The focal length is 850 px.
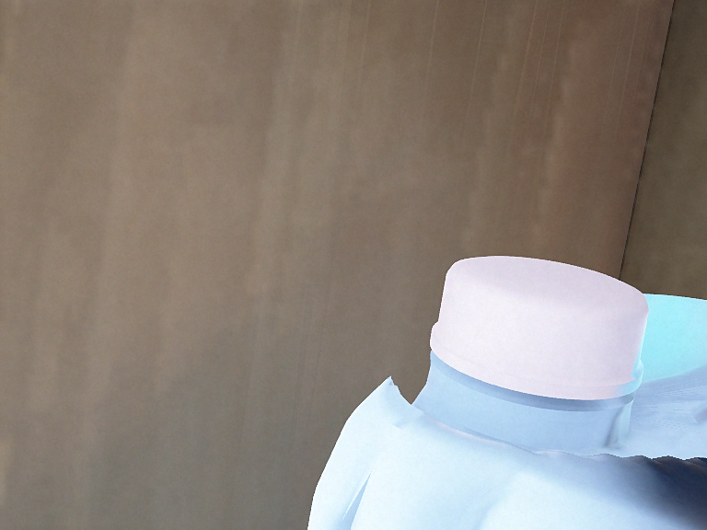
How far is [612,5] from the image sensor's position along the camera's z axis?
1.111 feet

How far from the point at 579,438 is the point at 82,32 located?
131mm

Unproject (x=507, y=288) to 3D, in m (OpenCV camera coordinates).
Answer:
(0.033, 0.005, 0.183)

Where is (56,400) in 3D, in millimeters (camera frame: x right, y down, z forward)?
(-62, 28, 177)

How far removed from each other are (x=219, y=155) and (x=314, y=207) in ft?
0.125

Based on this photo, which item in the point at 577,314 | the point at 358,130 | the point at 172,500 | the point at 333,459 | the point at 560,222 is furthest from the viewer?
the point at 560,222

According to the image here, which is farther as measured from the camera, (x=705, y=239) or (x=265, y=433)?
(x=705, y=239)

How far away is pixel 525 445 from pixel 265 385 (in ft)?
0.251

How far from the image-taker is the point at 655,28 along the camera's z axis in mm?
379

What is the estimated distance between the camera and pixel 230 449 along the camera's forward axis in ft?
0.733

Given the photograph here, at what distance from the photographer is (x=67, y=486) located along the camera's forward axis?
18.5 centimetres

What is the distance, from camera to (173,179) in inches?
7.36

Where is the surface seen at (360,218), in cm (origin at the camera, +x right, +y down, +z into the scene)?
(0.2, -1.3, 24.3)

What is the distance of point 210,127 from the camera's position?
7.54 inches

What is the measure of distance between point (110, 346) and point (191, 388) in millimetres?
29

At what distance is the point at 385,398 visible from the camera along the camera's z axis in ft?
0.495

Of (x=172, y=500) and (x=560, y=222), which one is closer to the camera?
(x=172, y=500)

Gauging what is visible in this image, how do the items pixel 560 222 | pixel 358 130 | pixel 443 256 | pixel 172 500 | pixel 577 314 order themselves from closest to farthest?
pixel 577 314
pixel 172 500
pixel 358 130
pixel 443 256
pixel 560 222

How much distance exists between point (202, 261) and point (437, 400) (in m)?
0.064

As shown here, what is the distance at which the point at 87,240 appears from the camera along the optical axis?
17.4 cm

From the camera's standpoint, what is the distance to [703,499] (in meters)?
0.119

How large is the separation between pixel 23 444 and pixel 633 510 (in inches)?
4.75
